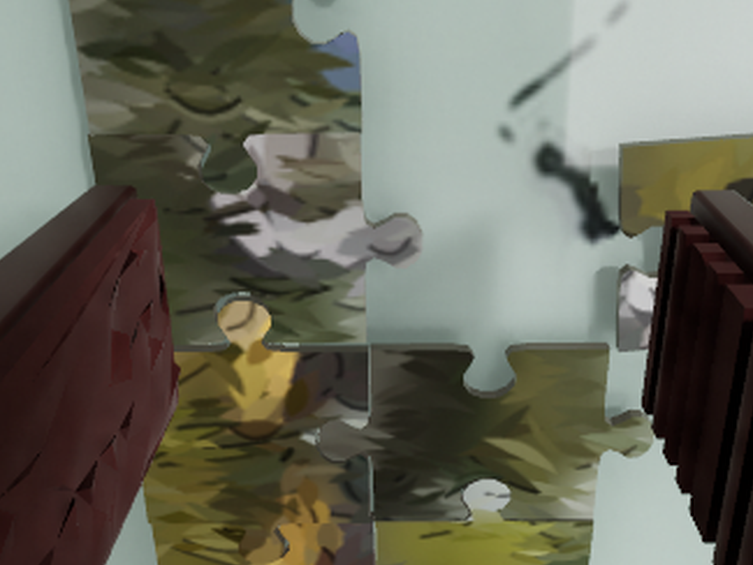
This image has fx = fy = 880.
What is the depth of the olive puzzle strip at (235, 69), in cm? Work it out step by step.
True size ≈ 3.2 cm
Opposite edges: (78, 69), (360, 69)
Size in the image = 360 - 78 = 282 px
Depth = focal length · true size / size in the image = 880 · 3.2 / 282 = 10.0 cm
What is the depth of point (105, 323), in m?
0.06
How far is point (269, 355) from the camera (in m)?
0.11
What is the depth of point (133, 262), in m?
0.07
